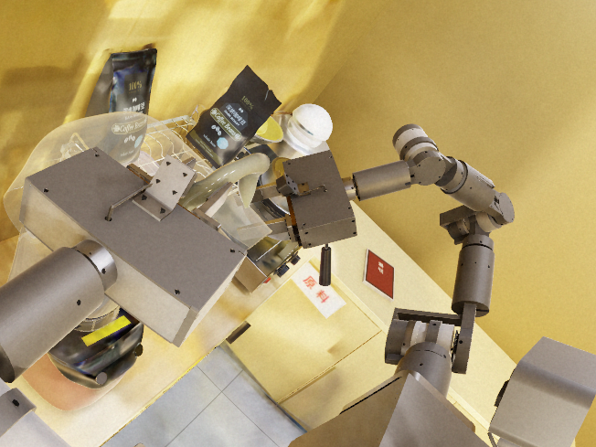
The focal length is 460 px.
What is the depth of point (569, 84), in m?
1.482
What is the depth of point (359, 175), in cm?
69.2
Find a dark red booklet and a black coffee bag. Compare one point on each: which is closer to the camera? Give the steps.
Dark red booklet: at (381, 273), depth ≈ 165.6 cm
Black coffee bag: at (252, 109), depth ≈ 100.2 cm
Compare the depths: 100.2 < 165.6
Answer: black coffee bag
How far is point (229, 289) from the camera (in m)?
1.179
